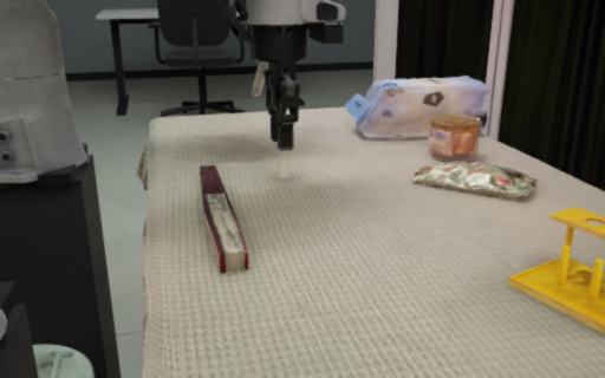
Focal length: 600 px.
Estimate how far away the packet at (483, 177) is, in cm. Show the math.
Real span ≈ 16.4 cm
Opposite edges: (420, 167), (535, 186)
Span in pixels = √((535 - 420)² + (186 - 167)²) = 117 px
Depth = focal length · real span / span in pixels = 600 · 16.4 / 117 = 84.1 cm
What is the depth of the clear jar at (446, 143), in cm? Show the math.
Real span ≈ 7.8 cm
Opposite edges: (429, 143), (478, 145)
Span in pixels = √((478 - 429)² + (145 - 143)²) = 49 px
Depth = focal length · real span / span in pixels = 600 · 7.8 / 49 = 95.5 cm
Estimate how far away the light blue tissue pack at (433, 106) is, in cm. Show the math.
Real span ≈ 25.3 cm
Opposite edges: (347, 110), (485, 104)
Span in pixels = √((485 - 347)² + (110 - 104)²) = 138 px
Depth = focal length · real span / span in pixels = 600 · 25.3 / 138 = 110.0 cm
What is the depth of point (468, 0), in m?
1.529
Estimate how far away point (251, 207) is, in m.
0.786
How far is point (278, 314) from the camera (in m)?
0.540
